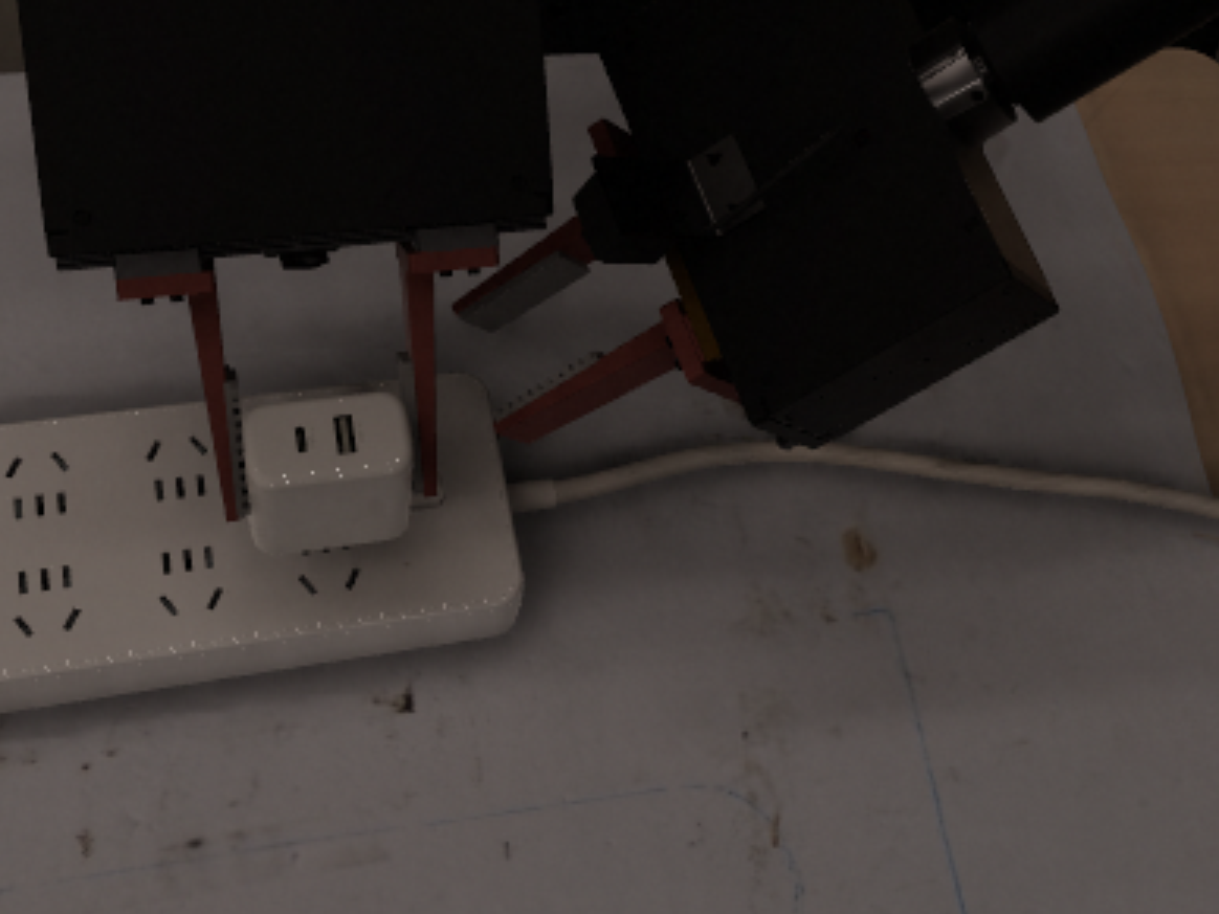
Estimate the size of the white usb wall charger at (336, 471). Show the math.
True span ≈ 4.6 cm
Endpoints: (248, 482), (414, 463)
Apparent span = √((414 − 248)² + (482 − 463)²) = 167 px
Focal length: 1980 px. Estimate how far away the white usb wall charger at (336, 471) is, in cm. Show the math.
Distance = focal length × true span ÷ apparent span = 1980 × 4.6 ÷ 167 = 54.5 cm
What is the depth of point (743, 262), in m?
0.576
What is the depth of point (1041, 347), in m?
0.764
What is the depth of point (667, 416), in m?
0.713
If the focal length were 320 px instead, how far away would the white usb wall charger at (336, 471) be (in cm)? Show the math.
Distance = focal length × true span ÷ apparent span = 320 × 4.6 ÷ 167 = 8.8 cm
